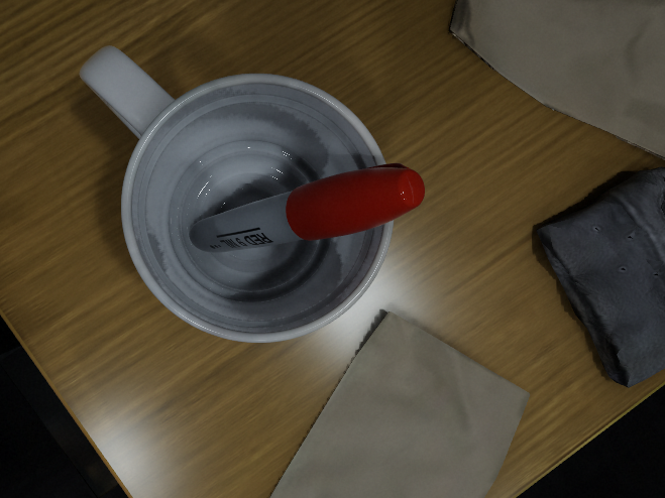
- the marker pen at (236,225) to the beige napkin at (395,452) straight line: 16.0 cm.
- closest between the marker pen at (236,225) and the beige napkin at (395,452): The marker pen.
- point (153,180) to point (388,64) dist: 16.3 cm.
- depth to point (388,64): 31.2 cm.
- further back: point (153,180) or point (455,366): Point (455,366).
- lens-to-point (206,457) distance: 29.1 cm.
